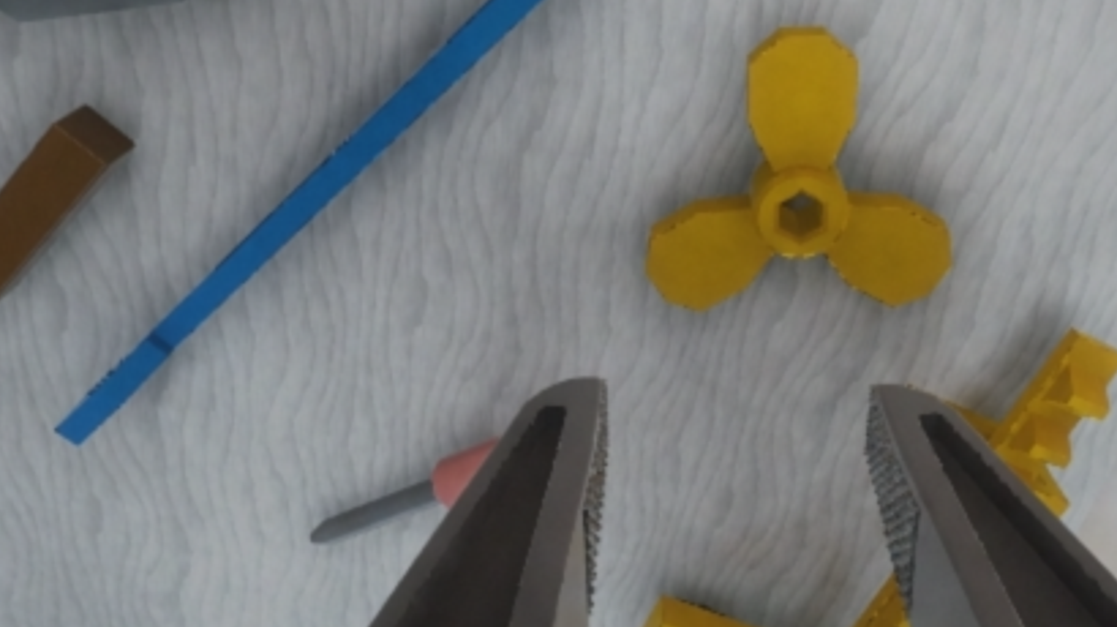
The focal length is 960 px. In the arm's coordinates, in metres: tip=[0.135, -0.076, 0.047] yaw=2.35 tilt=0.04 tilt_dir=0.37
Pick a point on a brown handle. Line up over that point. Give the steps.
Brown handle: pixel (25, 211)
Spot straight below the gripper: (726, 135)
Gap right in the picture: about -0.139 m
Gap up in the picture: about -0.011 m
Picture right, in the arm's axes = (cos(yaw), sin(yaw)) = (cos(2.35), sin(2.35)) = (-0.703, 0.711)
Picture up, in the arm's axes = (-sin(yaw), cos(yaw)) = (-0.711, -0.703)
Move = gap right * picture right + gap up * picture up = -0.139 * (-0.703, 0.711) + (-0.011) * (-0.711, -0.703) = (0.106, -0.091) m
New position = tip + move = (0.135, -0.076) + (0.106, -0.091) = (0.241, -0.167) m
Distance to move = sqrt(0.106^2 + (-0.091)^2) = 0.140 m
Lined up before moving (within 0.02 m)? 0.140 >= 0.02, so no
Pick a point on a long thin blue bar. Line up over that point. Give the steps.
Long thin blue bar: pixel (320, 186)
Spot straight below the gripper: (726, 135)
Gap right in the picture: about -0.081 m
Gap up in the picture: about -0.008 m
Picture right, in the arm's axes = (cos(yaw), sin(yaw)) = (cos(2.35), sin(2.35)) = (-0.703, 0.711)
Picture up, in the arm's axes = (-sin(yaw), cos(yaw)) = (-0.711, -0.703)
Move = gap right * picture right + gap up * picture up = -0.081 * (-0.703, 0.711) + (-0.008) * (-0.711, -0.703) = (0.063, -0.052) m
New position = tip + move = (0.135, -0.076) + (0.063, -0.052) = (0.198, -0.128) m
Distance to move = sqrt(0.063^2 + (-0.052)^2) = 0.082 m
Lined up before moving (within 0.02 m)? 0.082 >= 0.02, so no
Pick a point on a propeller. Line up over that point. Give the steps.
Propeller: pixel (698, 271)
Spot straight below the gripper: (726, 135)
Gap right in the picture: about -0.005 m
Gap up in the picture: about -0.025 m
Picture right, in the arm's axes = (cos(yaw), sin(yaw)) = (cos(2.35), sin(2.35)) = (-0.703, 0.711)
Picture up, in the arm's axes = (-sin(yaw), cos(yaw)) = (-0.711, -0.703)
Move = gap right * picture right + gap up * picture up = -0.005 * (-0.703, 0.711) + (-0.025) * (-0.711, -0.703) = (0.021, 0.014) m
New position = tip + move = (0.135, -0.076) + (0.021, 0.014) = (0.156, -0.062) m
Distance to move = sqrt(0.021^2 + 0.014^2) = 0.025 m
Lined up before moving (within 0.02 m)? 0.025 >= 0.02, so no
